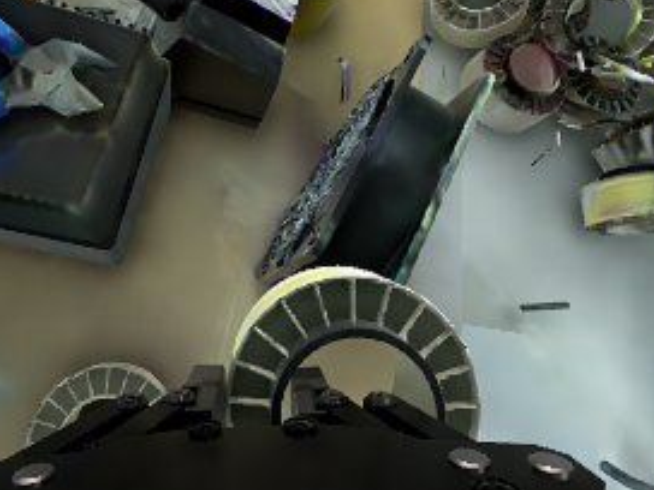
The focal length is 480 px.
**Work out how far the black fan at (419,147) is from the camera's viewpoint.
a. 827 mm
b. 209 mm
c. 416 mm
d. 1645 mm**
b.

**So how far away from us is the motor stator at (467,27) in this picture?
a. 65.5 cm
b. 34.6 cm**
b.

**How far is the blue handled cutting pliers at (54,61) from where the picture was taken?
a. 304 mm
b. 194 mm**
b.

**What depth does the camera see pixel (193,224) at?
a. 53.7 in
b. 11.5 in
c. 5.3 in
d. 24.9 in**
b.

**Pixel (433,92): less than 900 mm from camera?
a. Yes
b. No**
a.

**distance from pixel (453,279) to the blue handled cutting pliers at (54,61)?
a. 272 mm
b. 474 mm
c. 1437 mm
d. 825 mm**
a.

